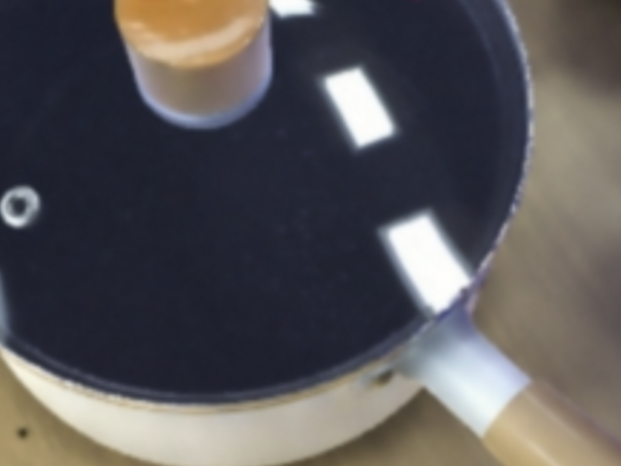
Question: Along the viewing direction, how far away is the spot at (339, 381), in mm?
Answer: 315mm from the camera.

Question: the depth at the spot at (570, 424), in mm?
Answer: Roughly 317mm from the viewpoint.

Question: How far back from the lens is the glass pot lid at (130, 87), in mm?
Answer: 333mm from the camera.

